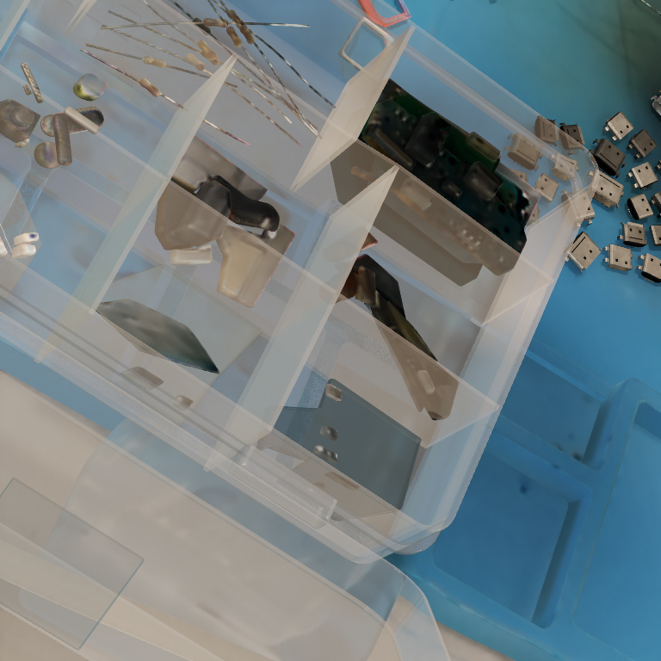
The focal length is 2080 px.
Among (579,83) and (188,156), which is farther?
(579,83)

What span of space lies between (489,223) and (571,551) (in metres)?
0.083

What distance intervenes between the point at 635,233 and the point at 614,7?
0.071 metres

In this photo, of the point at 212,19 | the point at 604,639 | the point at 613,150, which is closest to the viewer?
the point at 212,19

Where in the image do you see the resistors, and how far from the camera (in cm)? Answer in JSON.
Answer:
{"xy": [250, 37], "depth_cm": 48.6}

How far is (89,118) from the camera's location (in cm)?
47.8

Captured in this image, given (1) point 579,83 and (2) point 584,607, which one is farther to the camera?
(1) point 579,83

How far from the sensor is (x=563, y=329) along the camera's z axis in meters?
0.543

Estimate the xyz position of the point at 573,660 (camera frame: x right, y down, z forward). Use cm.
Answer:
(5.8, 7.9, 49.9)

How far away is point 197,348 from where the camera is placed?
0.468 meters

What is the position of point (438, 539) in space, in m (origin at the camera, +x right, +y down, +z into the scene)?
(0.026, 0.049, 0.492)

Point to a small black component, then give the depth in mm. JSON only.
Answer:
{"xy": [243, 216], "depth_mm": 485}

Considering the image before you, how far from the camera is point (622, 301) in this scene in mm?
555

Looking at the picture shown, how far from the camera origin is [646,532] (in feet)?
1.754

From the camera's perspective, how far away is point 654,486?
540 mm

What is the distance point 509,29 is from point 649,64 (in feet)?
0.152

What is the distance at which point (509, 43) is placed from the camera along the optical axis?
566mm

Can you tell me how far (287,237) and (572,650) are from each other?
0.394 feet

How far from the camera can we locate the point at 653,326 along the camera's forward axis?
0.557m
